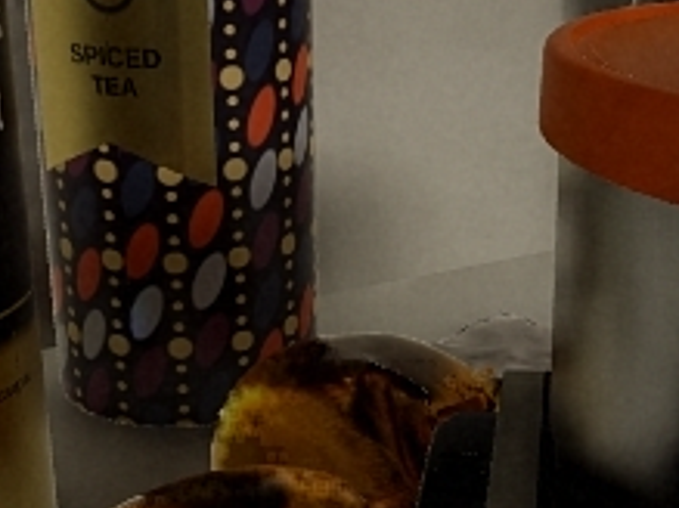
How far into the scene is the spot at <355, 72>, counting from the camera? In cm, please. Format: JSON -> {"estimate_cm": 45.3}
Say how far the spot at <606, 463> is from the spot at <305, 116>. In cm, please. Format: JSON -> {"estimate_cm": 26.0}
How far back from the spot at <606, 463> is the spot at <469, 314> along the optical axis? In cm, please. Format: JSON -> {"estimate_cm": 33.3}
Along the camera's depth axis, how much farther is the spot at <463, 292> than the spot at <10, 295>? In cm, please. Format: JSON -> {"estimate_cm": 19.1}
